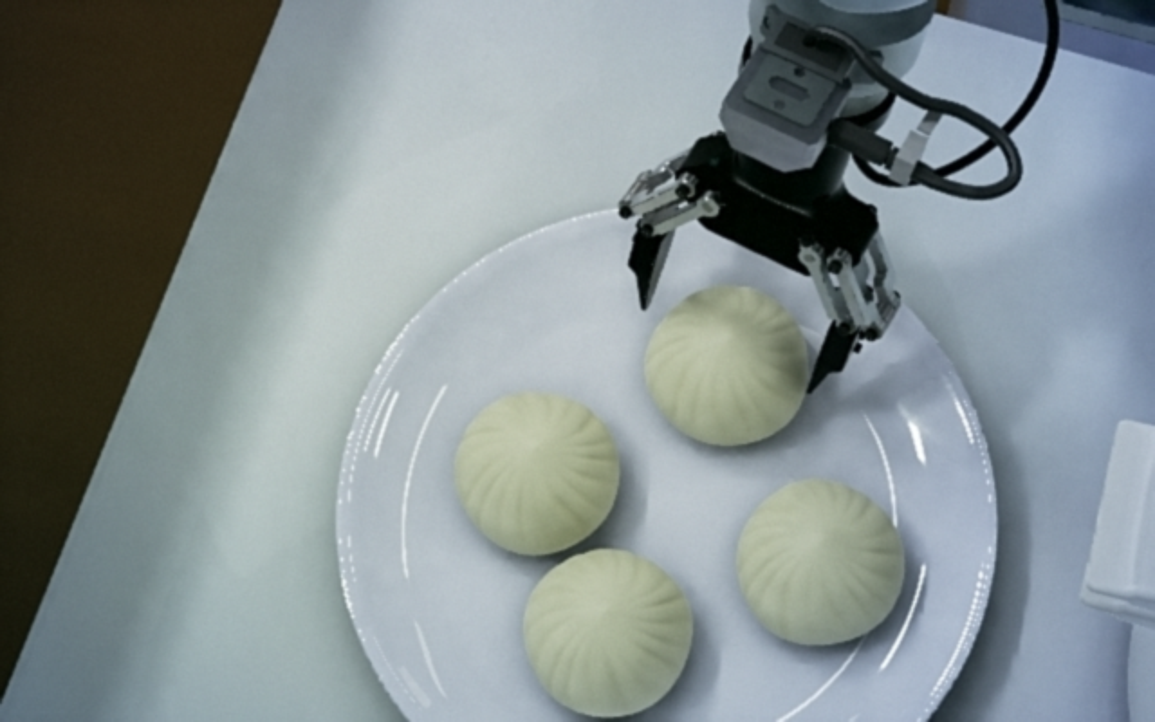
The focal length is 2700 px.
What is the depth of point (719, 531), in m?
1.298
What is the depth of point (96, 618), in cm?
129.7
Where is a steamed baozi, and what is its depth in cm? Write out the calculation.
Pixel: (701, 356)
Edges: (644, 365), (808, 365)
Span in pixels = 808 - 644 = 164 px
Physical span: about 7.8 cm
Depth = focal length * physical span / span in pixels = 2700 * 7.8 / 164 = 128.4 cm
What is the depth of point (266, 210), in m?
1.365
